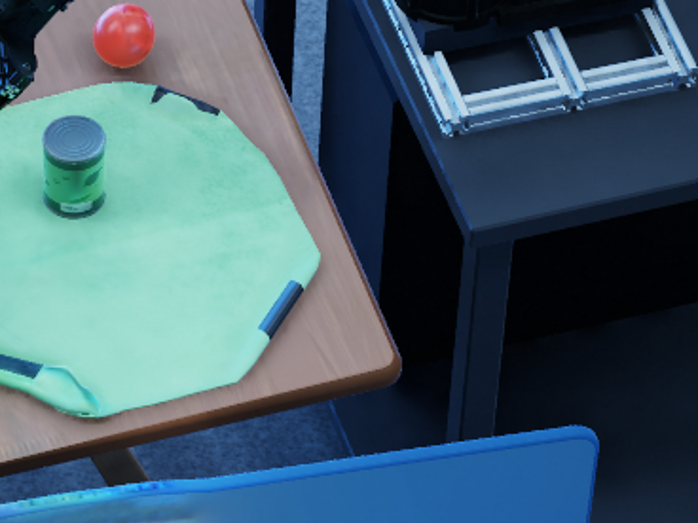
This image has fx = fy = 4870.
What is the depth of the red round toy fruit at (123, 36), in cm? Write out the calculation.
Physical span ~ 4.5 cm
Endpoints: (93, 36), (155, 36)
Span in pixels = 155 - 93 = 62 px
Distance = focal length * physical span / span in pixels = 4870 * 4.5 / 62 = 353.5 cm
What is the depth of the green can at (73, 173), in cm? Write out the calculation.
Physical span ~ 7.4 cm
Endpoints: (73, 116), (73, 219)
Span in pixels = 219 - 116 = 103 px
Distance = focal length * physical span / span in pixels = 4870 * 7.4 / 103 = 349.9 cm
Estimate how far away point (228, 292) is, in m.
3.394
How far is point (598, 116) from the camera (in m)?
3.545
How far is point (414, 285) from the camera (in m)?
3.989
